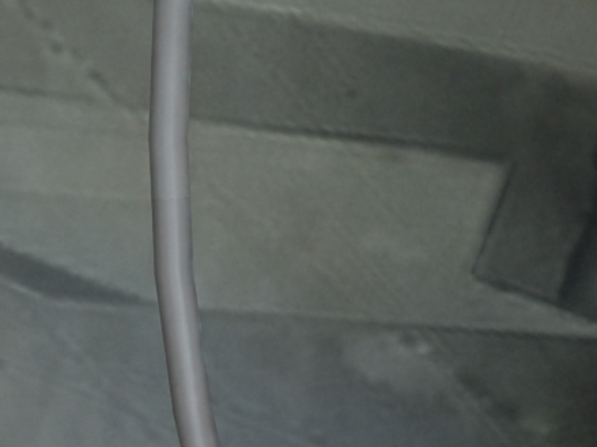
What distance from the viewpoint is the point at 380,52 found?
1.08 m

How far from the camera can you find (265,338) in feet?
3.44

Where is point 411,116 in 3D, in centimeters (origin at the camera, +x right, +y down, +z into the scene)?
(4.5, -4.3, 107.1)

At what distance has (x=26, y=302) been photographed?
104.8 centimetres

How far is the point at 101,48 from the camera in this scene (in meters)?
1.07

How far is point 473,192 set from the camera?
1.06 meters

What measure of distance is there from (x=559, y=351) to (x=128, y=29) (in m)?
0.21

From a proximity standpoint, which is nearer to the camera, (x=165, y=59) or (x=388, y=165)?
(x=165, y=59)

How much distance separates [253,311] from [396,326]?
56 mm

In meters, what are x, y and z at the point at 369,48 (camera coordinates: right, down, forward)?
(0.028, -0.070, 1.077)

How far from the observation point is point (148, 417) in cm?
103.9

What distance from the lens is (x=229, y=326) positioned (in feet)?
3.44

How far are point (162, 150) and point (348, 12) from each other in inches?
31.24

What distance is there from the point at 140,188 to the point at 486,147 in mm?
137

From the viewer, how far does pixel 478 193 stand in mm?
1064

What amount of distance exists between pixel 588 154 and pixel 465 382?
10.5 cm

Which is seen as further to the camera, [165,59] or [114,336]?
[114,336]

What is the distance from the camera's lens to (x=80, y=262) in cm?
105.3

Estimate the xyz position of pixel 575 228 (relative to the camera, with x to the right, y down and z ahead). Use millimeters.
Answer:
(109, 2, 1061)

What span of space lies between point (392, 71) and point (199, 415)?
788 millimetres
